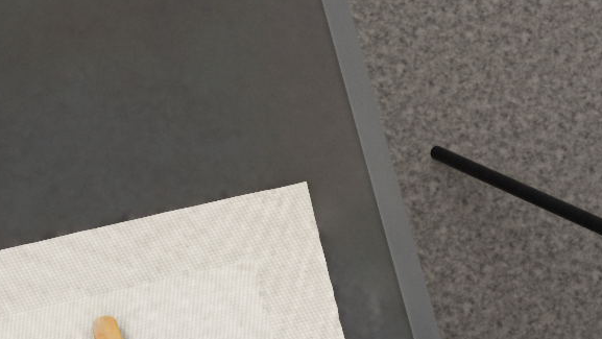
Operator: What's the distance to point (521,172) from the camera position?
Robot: 2.56 metres
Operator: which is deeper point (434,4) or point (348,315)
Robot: point (434,4)
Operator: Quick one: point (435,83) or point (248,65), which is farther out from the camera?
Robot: point (435,83)
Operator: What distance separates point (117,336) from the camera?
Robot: 1.66 metres
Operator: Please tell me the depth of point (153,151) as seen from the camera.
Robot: 1.71 metres
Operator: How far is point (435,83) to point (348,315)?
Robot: 0.95 metres
